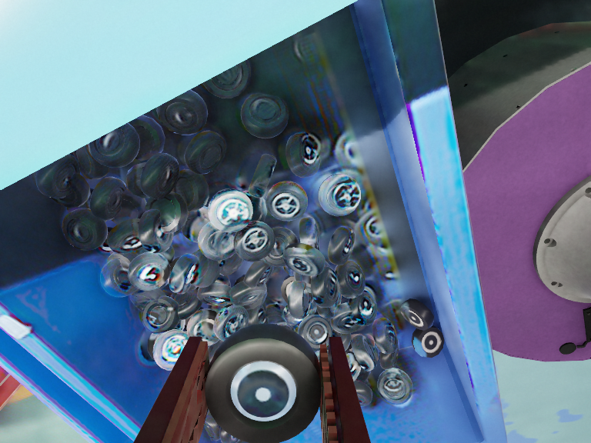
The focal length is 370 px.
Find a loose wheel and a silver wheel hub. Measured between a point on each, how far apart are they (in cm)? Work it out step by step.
Loose wheel: at (288, 195), depth ≈ 30.0 cm
Silver wheel hub: at (264, 392), depth ≈ 11.0 cm
Difference across the image ≈ 7.2 cm
Depth difference = 30.0 - 11.0 = 19.0 cm
Total distance = sqrt(difference across the image^2 + depth difference^2) = sqrt(7.2^2 + 19.0^2) = 20.3 cm
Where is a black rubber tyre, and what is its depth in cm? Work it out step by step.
Location: (297, 351)
Edges: (205, 383), (320, 383)
Span in the image = 320 - 205 = 115 px
Real span ≈ 3.4 cm
Depth = focal length * real span / span in the image = 370 * 3.4 / 115 = 10.9 cm
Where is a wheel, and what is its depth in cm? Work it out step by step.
Location: (248, 241)
Edges: (238, 255), (271, 228)
Span in the image = sqrt((271 - 238)^2 + (255 - 228)^2) = 43 px
Real span ≈ 3.4 cm
Depth = focal length * real span / span in the image = 370 * 3.4 / 43 = 29.3 cm
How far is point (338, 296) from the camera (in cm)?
36.7
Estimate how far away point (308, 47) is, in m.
0.25
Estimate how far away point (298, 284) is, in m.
0.32
